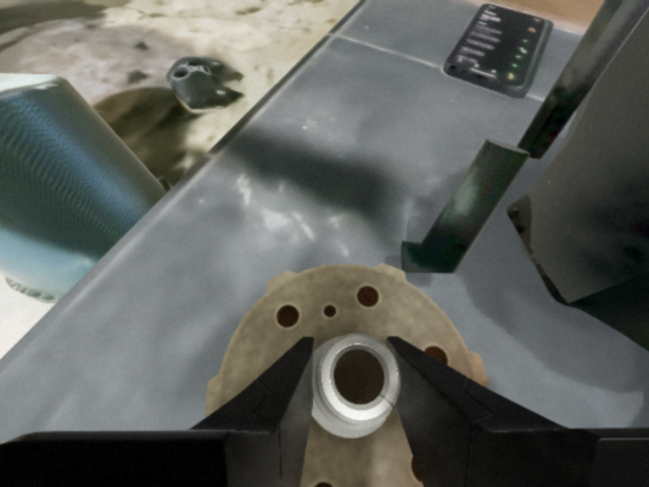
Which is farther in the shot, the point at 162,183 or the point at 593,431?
the point at 162,183

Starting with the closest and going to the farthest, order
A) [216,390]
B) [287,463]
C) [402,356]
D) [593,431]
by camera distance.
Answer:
1. [593,431]
2. [287,463]
3. [402,356]
4. [216,390]

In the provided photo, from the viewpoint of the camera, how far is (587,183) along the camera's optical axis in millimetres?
106

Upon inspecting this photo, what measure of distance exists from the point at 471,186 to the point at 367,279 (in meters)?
0.059

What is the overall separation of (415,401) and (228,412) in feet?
0.158

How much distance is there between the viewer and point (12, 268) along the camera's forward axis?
24.9 cm

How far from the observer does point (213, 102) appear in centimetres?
43.7

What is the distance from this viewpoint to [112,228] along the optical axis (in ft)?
0.888

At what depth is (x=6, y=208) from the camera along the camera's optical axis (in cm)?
19.7

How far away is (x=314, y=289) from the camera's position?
0.409 feet

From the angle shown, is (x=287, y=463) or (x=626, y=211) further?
(x=626, y=211)

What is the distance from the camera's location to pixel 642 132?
8.4 cm

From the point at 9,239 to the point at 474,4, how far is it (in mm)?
519

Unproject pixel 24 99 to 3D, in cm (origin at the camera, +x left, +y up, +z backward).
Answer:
(17.7, 8.5, -17.0)

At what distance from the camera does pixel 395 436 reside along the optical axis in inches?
3.90

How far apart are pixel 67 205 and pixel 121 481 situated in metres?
0.264

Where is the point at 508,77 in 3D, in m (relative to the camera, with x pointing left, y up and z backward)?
(-0.165, 0.149, -0.259)
